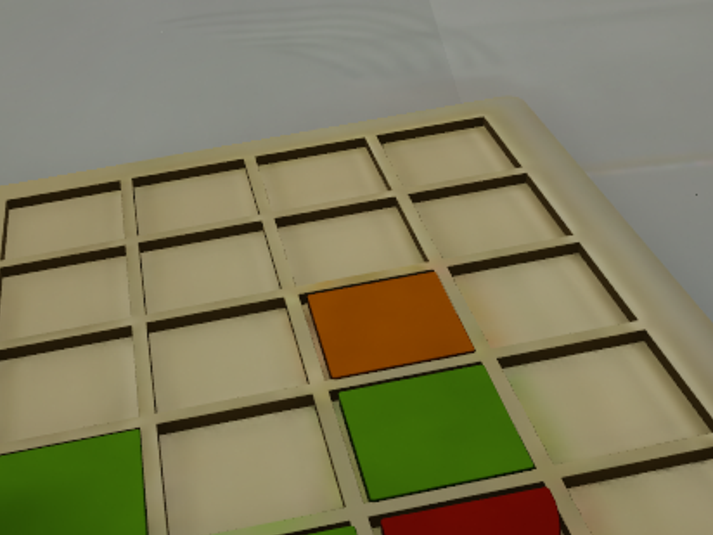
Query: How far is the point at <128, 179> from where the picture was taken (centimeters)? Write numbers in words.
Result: Twenty-five centimetres.
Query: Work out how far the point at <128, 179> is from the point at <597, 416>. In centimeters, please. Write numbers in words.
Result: Thirteen centimetres.
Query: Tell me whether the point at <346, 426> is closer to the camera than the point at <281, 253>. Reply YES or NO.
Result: YES.
